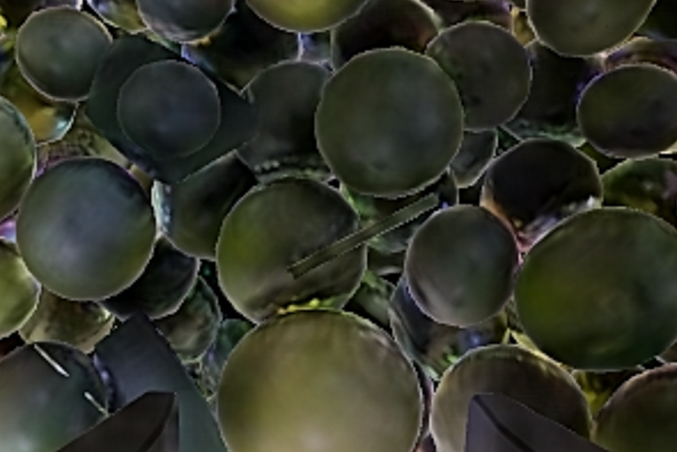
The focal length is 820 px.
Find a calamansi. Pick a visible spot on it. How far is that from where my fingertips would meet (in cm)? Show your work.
Where the fingertips would meet: at (322, 430), depth: about 11.1 cm
Calamansi: at (352, 384), depth: about 10.2 cm
Ahead = object depth - fingertip depth = 10.2 - 11.1 = -0.9 cm
Right of the fingertips: about 0.3 cm
Down from the fingertips: about -0.8 cm
Total distance = sqrt(ahead^2 + right^2 + down^2) = sqrt((-0.9)^2 + 0.3^2 + (-0.8)^2) = 1.2 cm
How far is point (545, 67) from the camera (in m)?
0.13
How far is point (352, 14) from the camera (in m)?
0.13
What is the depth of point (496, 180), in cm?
12.3
